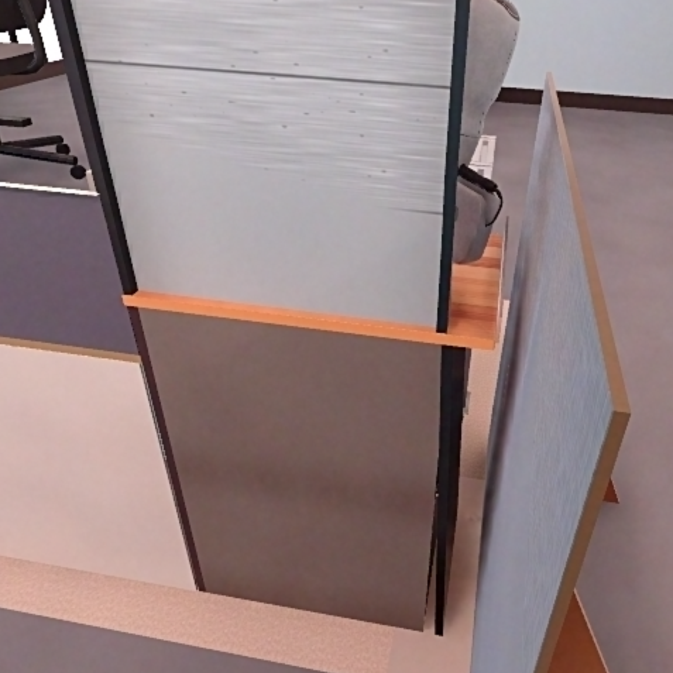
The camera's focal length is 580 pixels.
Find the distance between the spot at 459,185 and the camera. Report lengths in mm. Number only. 581
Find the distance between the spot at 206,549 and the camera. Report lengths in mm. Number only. 867
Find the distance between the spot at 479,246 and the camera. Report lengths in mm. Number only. 592
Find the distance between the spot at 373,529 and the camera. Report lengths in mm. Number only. 753
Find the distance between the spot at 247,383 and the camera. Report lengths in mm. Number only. 668
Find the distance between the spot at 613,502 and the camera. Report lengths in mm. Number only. 1010
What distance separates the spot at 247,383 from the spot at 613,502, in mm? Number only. 730
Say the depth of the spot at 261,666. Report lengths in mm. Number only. 834
